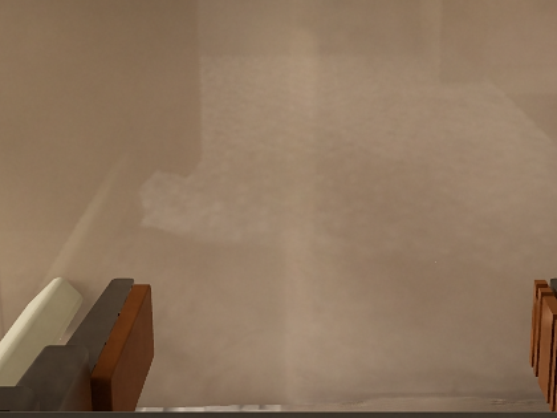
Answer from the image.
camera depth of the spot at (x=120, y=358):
16.4 cm
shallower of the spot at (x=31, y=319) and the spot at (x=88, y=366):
The spot at (x=88, y=366)
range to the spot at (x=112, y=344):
16.8 cm
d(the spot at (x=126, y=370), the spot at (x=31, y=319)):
91.3 cm
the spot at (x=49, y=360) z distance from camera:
15.1 cm
